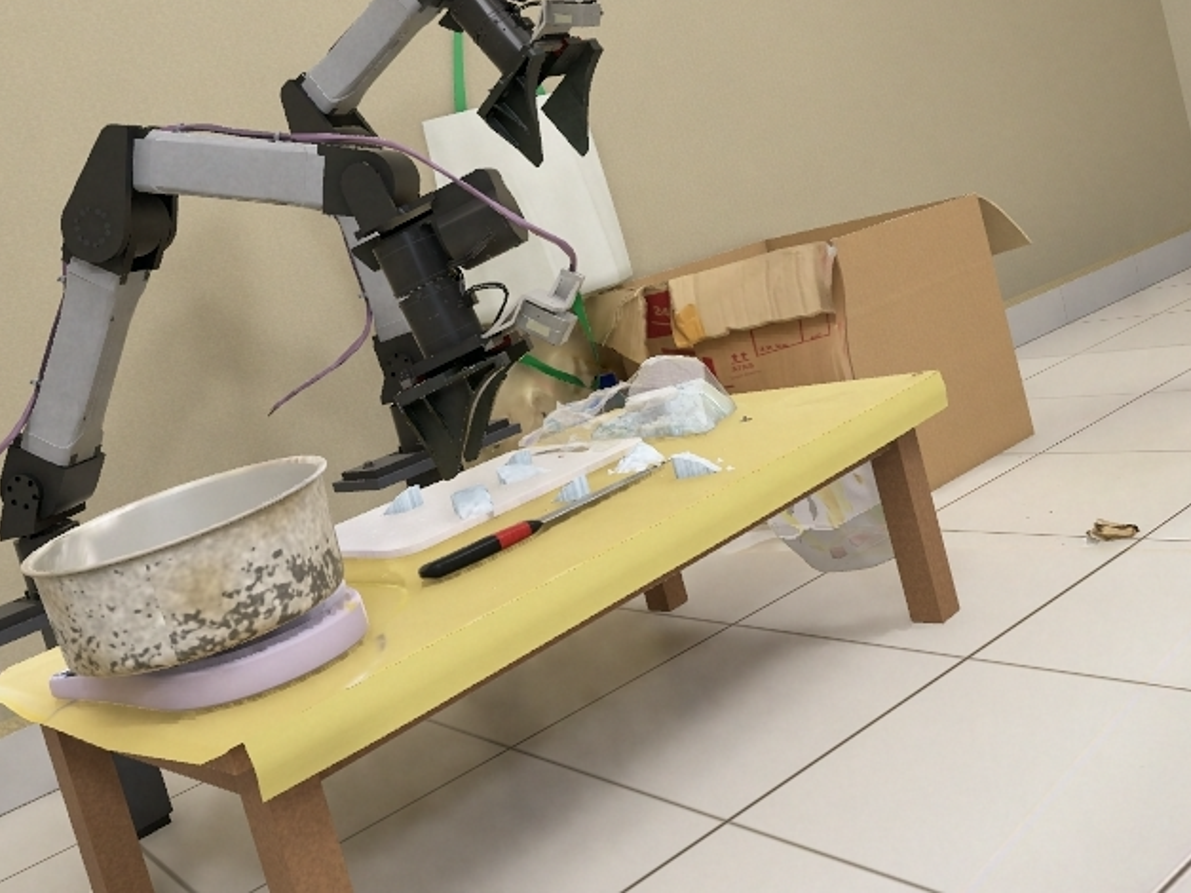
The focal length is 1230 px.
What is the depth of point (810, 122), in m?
2.228
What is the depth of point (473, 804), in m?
1.075
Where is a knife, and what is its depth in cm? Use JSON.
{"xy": [527, 529], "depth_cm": 95.3}
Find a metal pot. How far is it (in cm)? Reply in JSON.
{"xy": [185, 608], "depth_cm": 71.8}
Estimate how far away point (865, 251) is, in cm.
161.9
